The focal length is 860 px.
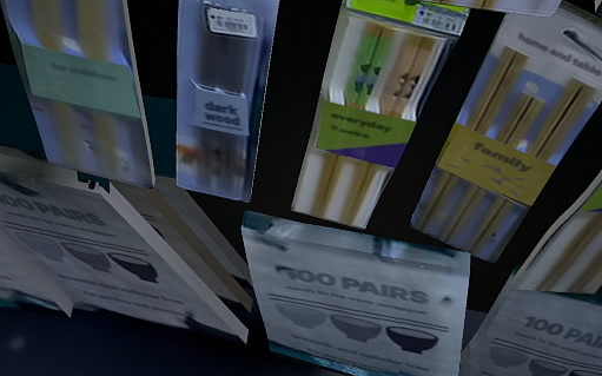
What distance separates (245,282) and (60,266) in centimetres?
23.7

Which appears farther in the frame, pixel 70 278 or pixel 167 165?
pixel 70 278

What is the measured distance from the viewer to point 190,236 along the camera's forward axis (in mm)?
936

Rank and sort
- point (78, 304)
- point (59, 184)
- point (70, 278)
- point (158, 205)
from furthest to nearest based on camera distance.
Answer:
point (78, 304)
point (70, 278)
point (158, 205)
point (59, 184)

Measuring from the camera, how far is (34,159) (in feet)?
2.724

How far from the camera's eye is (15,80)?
823 mm

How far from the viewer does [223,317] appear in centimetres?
98.9

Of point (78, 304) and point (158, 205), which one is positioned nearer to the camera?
point (158, 205)

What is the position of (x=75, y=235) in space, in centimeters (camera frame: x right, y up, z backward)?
(-22.6, -4.7, -86.1)

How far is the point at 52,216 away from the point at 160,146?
0.135 metres

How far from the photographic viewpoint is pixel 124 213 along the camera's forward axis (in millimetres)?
814

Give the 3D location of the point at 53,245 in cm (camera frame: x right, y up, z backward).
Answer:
(-25.8, -6.0, -89.2)

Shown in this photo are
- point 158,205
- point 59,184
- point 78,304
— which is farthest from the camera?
point 78,304

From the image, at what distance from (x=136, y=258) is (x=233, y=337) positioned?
201mm

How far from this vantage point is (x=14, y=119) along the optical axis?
0.796 m

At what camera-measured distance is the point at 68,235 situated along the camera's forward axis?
0.864 meters

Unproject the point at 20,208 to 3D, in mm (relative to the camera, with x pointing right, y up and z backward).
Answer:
(-272, -19, -831)

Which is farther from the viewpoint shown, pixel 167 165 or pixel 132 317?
pixel 132 317

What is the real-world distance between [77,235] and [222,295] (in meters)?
0.231

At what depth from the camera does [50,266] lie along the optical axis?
941mm

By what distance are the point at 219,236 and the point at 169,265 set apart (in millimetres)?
125

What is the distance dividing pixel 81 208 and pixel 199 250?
18.0cm

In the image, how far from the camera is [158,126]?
32.09 inches
